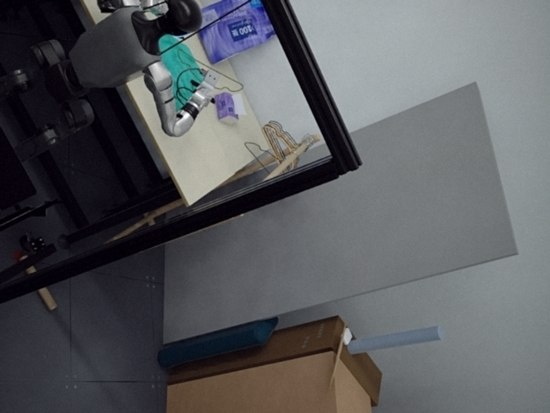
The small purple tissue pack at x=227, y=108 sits 2.82 meters from the camera.
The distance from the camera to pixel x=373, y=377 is 2.89 meters.
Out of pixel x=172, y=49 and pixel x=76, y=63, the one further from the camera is pixel x=172, y=49.
